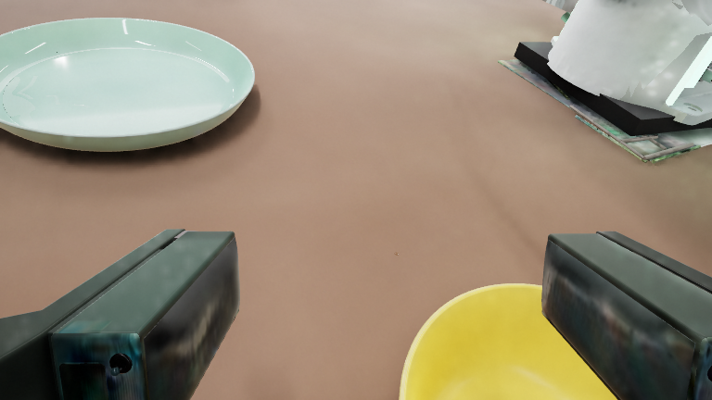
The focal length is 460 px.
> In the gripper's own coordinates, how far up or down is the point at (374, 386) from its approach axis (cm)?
down: 7.8
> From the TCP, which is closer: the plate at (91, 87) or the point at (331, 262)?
point at (331, 262)
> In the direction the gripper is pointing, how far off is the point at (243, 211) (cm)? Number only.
14.7
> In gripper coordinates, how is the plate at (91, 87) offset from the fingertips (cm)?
left: 19.7, up: 5.0, forward: 23.0
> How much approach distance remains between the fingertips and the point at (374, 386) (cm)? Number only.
6.5
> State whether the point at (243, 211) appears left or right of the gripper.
left
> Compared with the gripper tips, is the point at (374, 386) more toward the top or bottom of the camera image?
bottom
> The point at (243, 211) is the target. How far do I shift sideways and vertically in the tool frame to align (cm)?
left: 7.2, down: 2.2
